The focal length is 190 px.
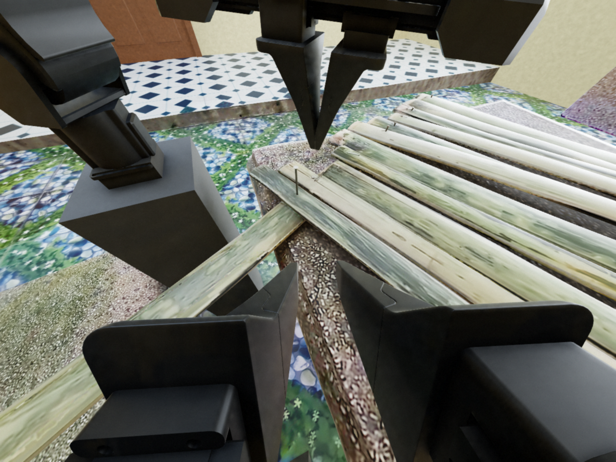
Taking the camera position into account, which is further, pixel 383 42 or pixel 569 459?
pixel 383 42

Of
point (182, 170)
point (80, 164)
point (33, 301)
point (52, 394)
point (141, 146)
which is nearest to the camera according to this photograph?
point (52, 394)

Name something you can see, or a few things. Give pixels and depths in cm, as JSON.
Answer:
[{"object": "green bamboo slat panel", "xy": [578, 255], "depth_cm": 15.4}]

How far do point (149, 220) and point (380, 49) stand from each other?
29.6 cm

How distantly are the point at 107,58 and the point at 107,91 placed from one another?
45 mm

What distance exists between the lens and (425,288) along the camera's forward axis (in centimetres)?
13.5

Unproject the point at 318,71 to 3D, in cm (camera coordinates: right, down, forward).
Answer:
(0.7, -11.4, 13.6)

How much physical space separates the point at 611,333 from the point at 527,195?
0.188 meters

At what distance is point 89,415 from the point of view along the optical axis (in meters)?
0.261

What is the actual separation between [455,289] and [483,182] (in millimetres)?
205

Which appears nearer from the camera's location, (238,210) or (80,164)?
(238,210)

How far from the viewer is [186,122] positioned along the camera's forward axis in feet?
5.126

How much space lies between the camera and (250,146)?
1.396 meters

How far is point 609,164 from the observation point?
23.1 centimetres

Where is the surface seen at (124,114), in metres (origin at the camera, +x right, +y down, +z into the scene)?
(-0.203, -0.129, 0.211)

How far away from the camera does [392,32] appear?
10.3 centimetres

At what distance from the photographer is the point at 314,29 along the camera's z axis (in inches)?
4.86

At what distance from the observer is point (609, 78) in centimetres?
57.9
